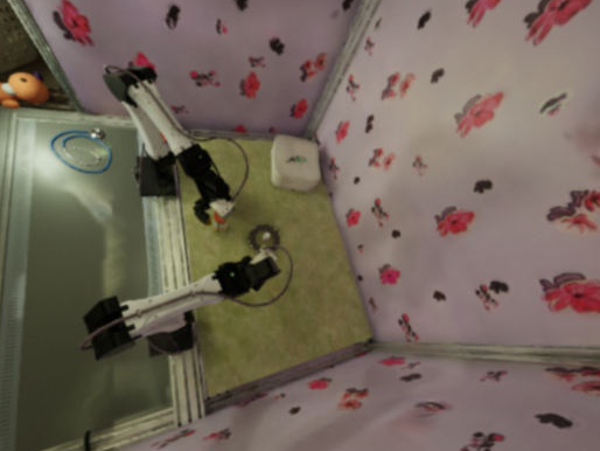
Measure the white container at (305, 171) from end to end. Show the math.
Real size ≈ 27.8 cm
Endpoints: (295, 137), (295, 190)
Size in pixels = 190 − 137 = 53 px
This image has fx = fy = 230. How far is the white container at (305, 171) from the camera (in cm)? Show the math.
Distance from the camera = focal length × real size / size in pixels = 230 × 27.8 / 53 = 120.6 cm
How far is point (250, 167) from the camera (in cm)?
115.4
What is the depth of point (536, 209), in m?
0.526
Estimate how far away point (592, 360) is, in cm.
44.5
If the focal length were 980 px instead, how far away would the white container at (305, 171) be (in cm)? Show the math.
Distance from the camera = focal length × real size / size in pixels = 980 × 27.8 / 53 = 514.0 cm
